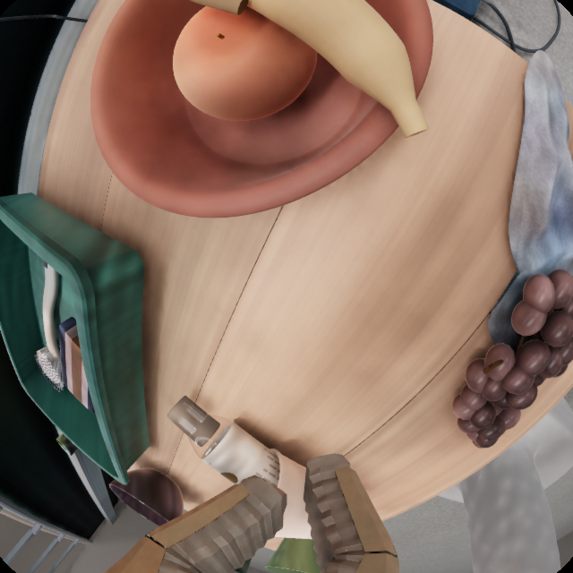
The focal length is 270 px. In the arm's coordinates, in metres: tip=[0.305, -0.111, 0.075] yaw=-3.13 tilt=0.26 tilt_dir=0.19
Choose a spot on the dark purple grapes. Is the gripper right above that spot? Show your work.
Dark purple grapes: pixel (520, 377)
Where the gripper would land: (323, 353)
Gap right in the picture: about 0.129 m
Gap up in the picture: about 0.017 m, ignoring height (the point only appears below the landing spot because of the viewpoint)
Picture right, in the arm's axes = (cos(yaw), sin(yaw)) = (cos(-3.13), sin(-3.13)) = (-1.000, -0.012)
Picture up, in the arm's axes = (-sin(yaw), cos(yaw)) = (0.012, -1.000)
Move = gap right * picture right + gap up * picture up = 0.129 * (-1.000, -0.012) + 0.017 * (0.012, -1.000) = (-0.129, -0.019) m
New position = tip + move = (0.305, -0.111) + (-0.129, -0.019) = (0.176, -0.130) m
Distance to move = sqrt((-0.129)^2 + (-0.019)^2) = 0.130 m
Lined up (within 0.02 m)? 0.130 >= 0.02, so no
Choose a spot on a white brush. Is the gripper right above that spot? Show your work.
White brush: pixel (52, 363)
Where the gripper would land: (323, 353)
Gap right in the picture: about -0.361 m
Gap up in the picture: about -0.088 m
Picture right, in the arm's axes = (cos(yaw), sin(yaw)) = (cos(-3.13), sin(-3.13)) = (-1.000, -0.012)
Picture up, in the arm's axes = (-sin(yaw), cos(yaw)) = (0.012, -1.000)
Move = gap right * picture right + gap up * picture up = -0.361 * (-1.000, -0.012) + (-0.088) * (0.012, -1.000) = (0.360, 0.092) m
New position = tip + move = (0.305, -0.111) + (0.360, 0.092) = (0.665, -0.019) m
Distance to move = sqrt(0.360^2 + 0.092^2) = 0.372 m
Lined up (within 0.02 m)? 0.372 >= 0.02, so no
